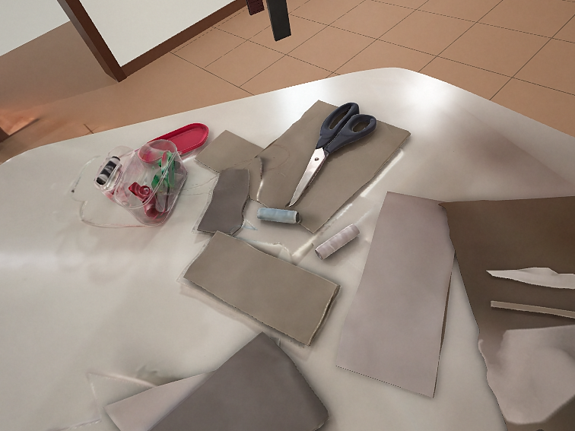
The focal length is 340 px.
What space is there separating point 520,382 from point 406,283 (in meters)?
0.122

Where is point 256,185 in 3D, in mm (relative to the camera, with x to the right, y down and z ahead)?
(-43, -42, 475)

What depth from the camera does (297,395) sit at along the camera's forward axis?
0.976 ft

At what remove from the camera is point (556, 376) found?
28.3 cm

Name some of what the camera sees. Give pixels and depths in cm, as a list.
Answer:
- clear plastic box (145, 156): 50.7 cm
- long pale pink sheet (410, 275): 35.8 cm
- dark grey fabric strip (223, 213): 45.2 cm
- blue handled scissors (341, 134): 48.7 cm
- brown fabric rectangle (299, 296): 36.5 cm

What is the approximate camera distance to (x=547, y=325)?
12.04 inches

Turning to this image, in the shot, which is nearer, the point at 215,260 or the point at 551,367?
the point at 551,367

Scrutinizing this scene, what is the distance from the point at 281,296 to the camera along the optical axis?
1.212 ft

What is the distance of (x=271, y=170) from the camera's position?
1.598 ft

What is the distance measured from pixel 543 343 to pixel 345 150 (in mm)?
310

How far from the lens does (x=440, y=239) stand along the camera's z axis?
14.79 inches

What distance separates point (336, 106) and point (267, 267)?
298 mm

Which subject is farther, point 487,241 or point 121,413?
point 487,241

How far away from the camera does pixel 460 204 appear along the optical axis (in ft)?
1.290

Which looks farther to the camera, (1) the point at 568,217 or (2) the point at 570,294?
(1) the point at 568,217

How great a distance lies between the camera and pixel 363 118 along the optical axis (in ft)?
1.648

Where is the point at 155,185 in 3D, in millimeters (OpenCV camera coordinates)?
(-197, -45, 506)

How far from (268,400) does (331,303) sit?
11.1 cm
